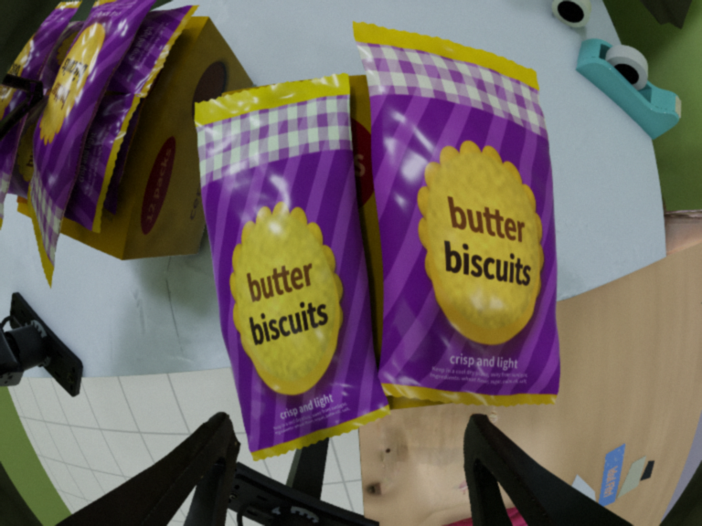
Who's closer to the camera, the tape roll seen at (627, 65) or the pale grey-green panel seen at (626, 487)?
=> The tape roll is nearer the lens.
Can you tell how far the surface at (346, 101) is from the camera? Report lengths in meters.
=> Estimated at 0.134 m.
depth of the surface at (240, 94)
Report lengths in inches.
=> Close to 5.2 in.
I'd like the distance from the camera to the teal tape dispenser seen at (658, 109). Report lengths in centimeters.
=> Roughly 25.0 cm.
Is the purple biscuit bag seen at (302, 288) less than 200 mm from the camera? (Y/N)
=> Y.
